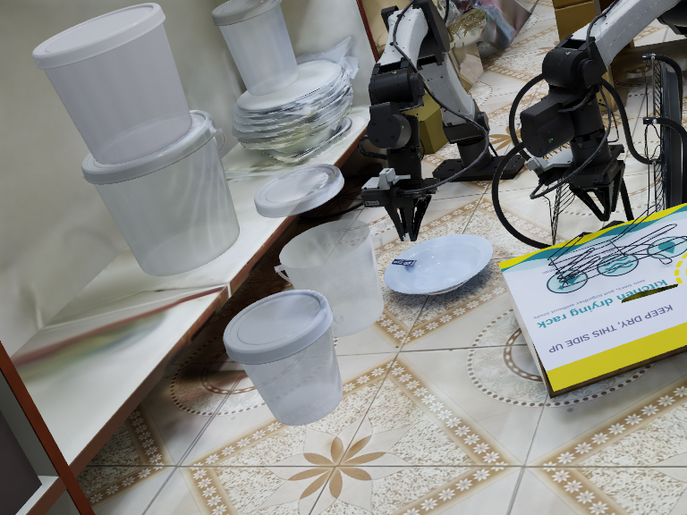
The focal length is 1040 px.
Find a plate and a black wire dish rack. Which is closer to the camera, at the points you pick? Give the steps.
Plate: at (456, 258), depth ≈ 189.7 cm
Black wire dish rack: at (669, 122), depth ≈ 164.3 cm
Compare the depths: 164.3 < 189.7
Closer: black wire dish rack
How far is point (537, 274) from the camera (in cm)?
156.9
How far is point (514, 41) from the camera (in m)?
2.966
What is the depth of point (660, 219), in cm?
159.8
